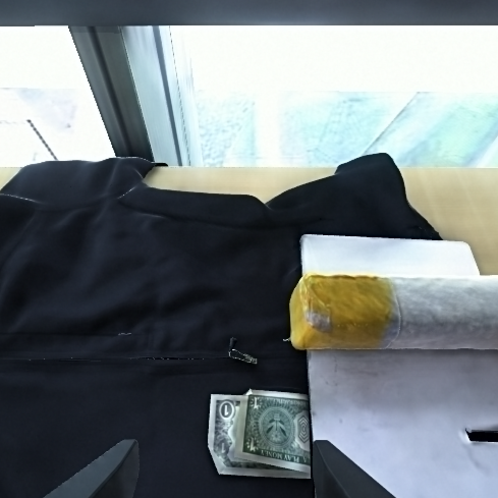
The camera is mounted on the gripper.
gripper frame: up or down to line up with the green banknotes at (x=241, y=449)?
It's down in the gripper's frame.
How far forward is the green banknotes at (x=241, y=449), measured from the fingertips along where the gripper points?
187 millimetres forward.
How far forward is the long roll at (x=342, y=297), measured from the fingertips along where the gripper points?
220 millimetres forward.
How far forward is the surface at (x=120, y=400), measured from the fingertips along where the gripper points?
225 millimetres forward.
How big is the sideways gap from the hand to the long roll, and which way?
I'd say 94 millimetres to the right.
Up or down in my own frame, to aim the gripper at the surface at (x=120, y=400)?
It's down.
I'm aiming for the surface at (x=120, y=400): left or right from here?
Easy: left.
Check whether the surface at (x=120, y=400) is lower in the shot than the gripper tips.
No.
